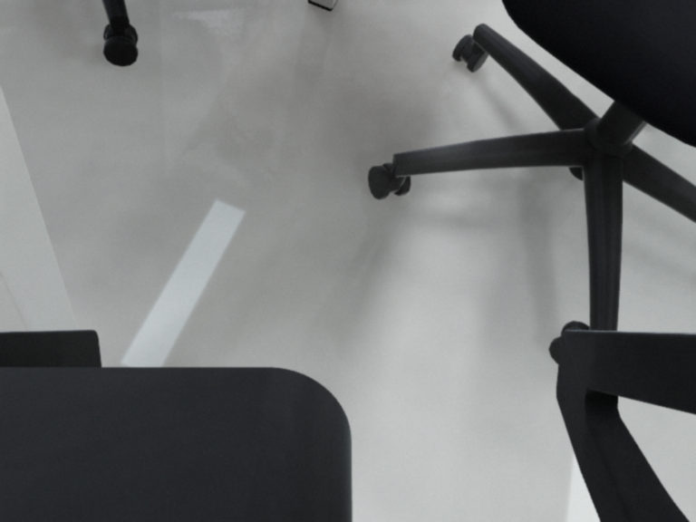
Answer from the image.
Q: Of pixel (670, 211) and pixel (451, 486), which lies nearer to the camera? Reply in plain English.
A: pixel (451, 486)
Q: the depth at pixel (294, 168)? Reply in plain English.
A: Close to 1.043 m.
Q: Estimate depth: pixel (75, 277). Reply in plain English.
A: It's roughly 0.868 m from the lens.
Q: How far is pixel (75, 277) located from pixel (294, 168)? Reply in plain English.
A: Approximately 0.370 m.
